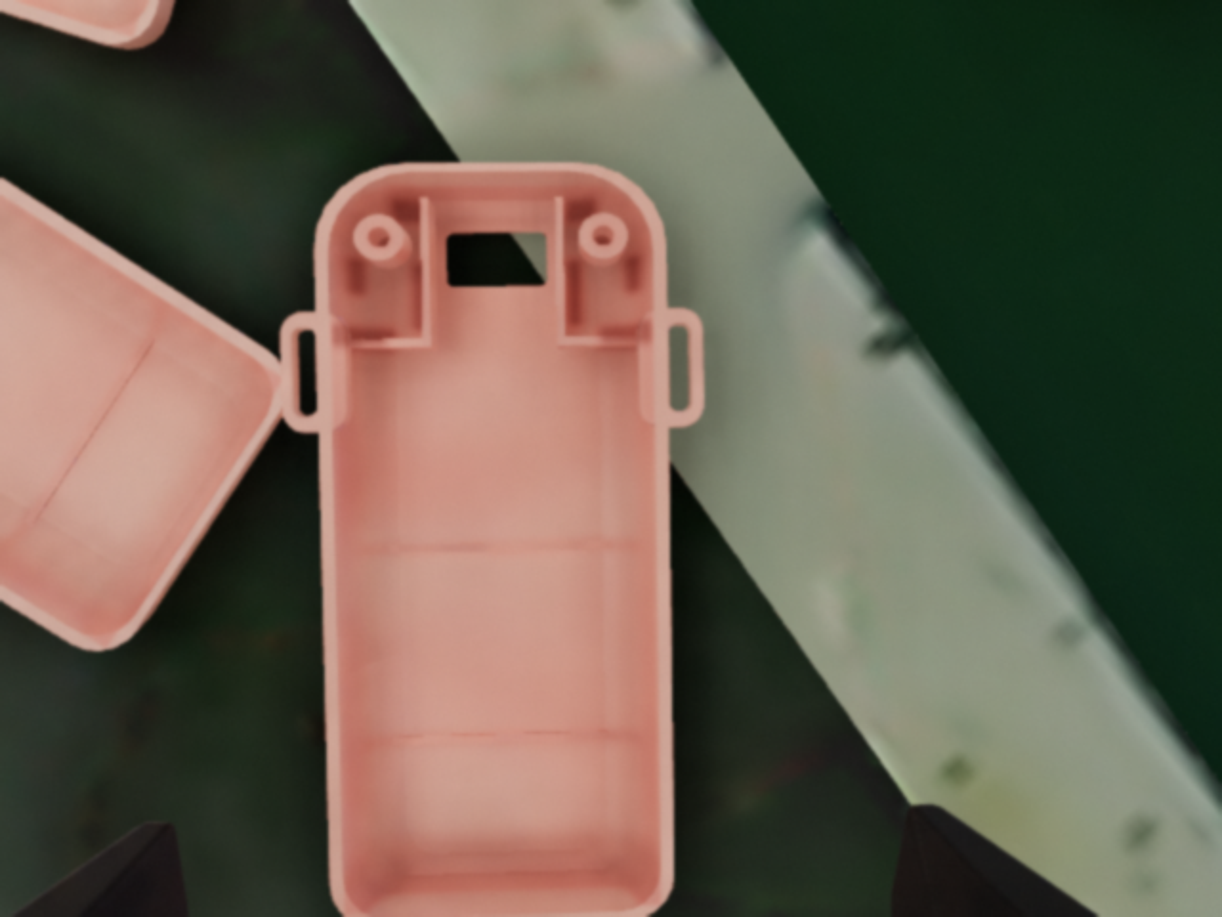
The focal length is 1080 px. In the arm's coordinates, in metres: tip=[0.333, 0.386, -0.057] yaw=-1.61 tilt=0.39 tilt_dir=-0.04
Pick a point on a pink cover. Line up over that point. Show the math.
Pink cover: pixel (440, 444)
Where the gripper would land: (545, 766)
Error right in the image ≈ -0.014 m
Error up in the image ≈ 0.042 m
Image right, in the arm's axes = (cos(yaw), sin(yaw)) = (cos(-1.61), sin(-1.61)) = (-0.039, -0.999)
Image up, in the arm's axes = (-sin(yaw), cos(yaw)) = (0.999, -0.039)
Move = error right × image right + error up × image up = -0.014 × (-0.039, -0.999) + 0.042 × (0.999, -0.039) = (0.043, 0.012) m
Target = tip + move = (0.333, 0.386) + (0.043, 0.012) = (0.376, 0.398) m
Distance to move = √(0.043² + 0.012²) = 0.045 m
Already lined up (within 0.02 m)? 0.045 ≥ 0.02, so no
